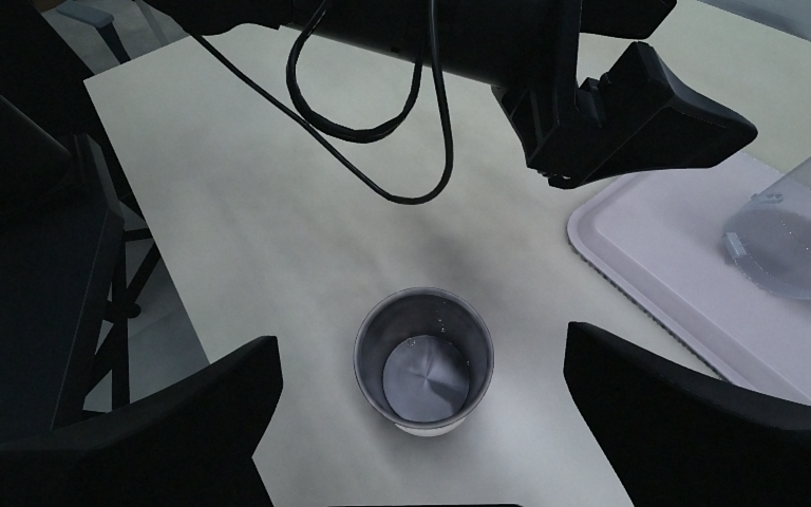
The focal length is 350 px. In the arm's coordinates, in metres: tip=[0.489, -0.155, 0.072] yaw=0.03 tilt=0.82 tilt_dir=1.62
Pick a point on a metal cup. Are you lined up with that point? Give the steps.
Metal cup: at (414, 330)
Where the gripper would land if it went straight down: (427, 400)
Error right in the image ~ -0.007 m
Error up in the image ~ 0.044 m
Image right, in the arm's axes = (cos(yaw), sin(yaw)) = (cos(0.03), sin(0.03)) = (1.000, 0.030)
Image up, in the arm's axes = (-sin(yaw), cos(yaw)) = (-0.030, 1.000)
Move = error right * image right + error up * image up = -0.007 * (1.000, 0.030) + 0.044 * (-0.030, 1.000) = (-0.008, 0.044) m
New position = tip + move = (0.489, -0.155) + (-0.008, 0.044) = (0.481, -0.111) m
Distance to move = sqrt((-0.008)**2 + 0.044**2) = 0.045 m
Lined up (within 0.02 m)? 0.045 >= 0.02, so no
